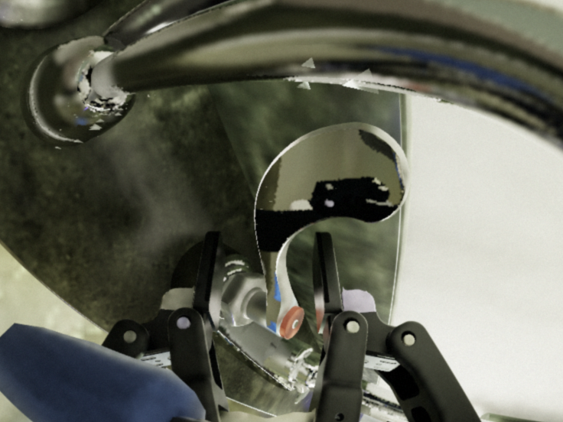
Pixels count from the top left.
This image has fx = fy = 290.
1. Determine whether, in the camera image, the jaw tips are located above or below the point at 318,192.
below
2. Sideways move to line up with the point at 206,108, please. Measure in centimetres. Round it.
left: 3 centimetres
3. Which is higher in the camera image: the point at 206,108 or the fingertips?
the point at 206,108
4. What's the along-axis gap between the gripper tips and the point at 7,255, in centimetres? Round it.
1 centimetre
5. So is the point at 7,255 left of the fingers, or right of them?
left
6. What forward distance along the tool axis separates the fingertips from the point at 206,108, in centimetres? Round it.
6 centimetres
